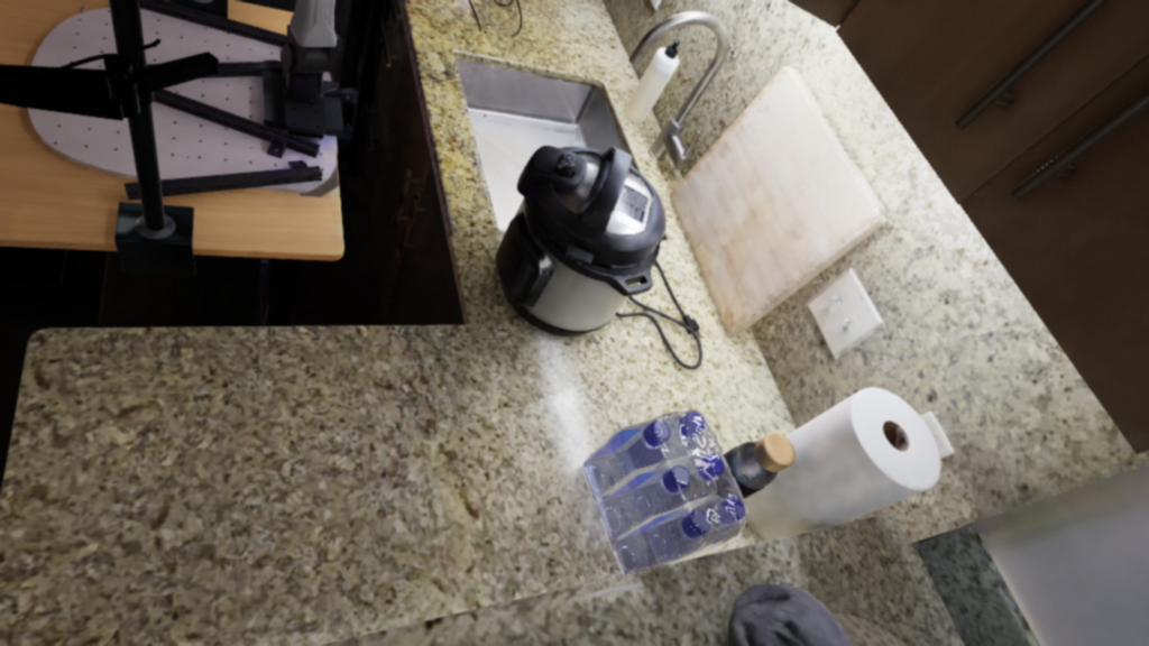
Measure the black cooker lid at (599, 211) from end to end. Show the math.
Physical size ≈ 22.5 cm
Edge pixels: (552, 145), (636, 262)
Size in pixels = √((636 - 552)² + (262 - 145)²) = 144 px
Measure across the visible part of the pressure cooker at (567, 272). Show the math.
Physical size ≈ 26.0 cm
Edge pixels: (496, 257), (649, 289)
Size in pixels = √((649 - 496)² + (289 - 257)²) = 156 px
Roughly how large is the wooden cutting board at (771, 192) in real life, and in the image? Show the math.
Physical size ≈ 37.1 cm
Edge pixels: (693, 252), (841, 140)
Size in pixels = √((841 - 693)² + (252 - 140)²) = 186 px
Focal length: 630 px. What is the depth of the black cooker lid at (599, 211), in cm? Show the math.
Distance = focal length · physical size / size in pixels = 630 · 22.5 / 144 = 98.4 cm
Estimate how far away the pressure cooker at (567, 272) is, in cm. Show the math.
Distance = focal length · physical size / size in pixels = 630 · 26.0 / 156 = 105.0 cm
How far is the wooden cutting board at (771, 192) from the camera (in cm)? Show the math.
Distance = focal length · physical size / size in pixels = 630 · 37.1 / 186 = 125.7 cm
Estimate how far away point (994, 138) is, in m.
0.609
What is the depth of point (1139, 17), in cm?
51.0
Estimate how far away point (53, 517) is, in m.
0.685
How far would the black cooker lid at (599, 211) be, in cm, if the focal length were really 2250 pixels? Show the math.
Distance = focal length · physical size / size in pixels = 2250 · 22.5 / 144 = 351.6 cm
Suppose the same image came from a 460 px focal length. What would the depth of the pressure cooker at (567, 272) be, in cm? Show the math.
Distance = focal length · physical size / size in pixels = 460 · 26.0 / 156 = 76.7 cm
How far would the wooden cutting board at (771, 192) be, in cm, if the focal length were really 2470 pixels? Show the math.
Distance = focal length · physical size / size in pixels = 2470 · 37.1 / 186 = 492.7 cm
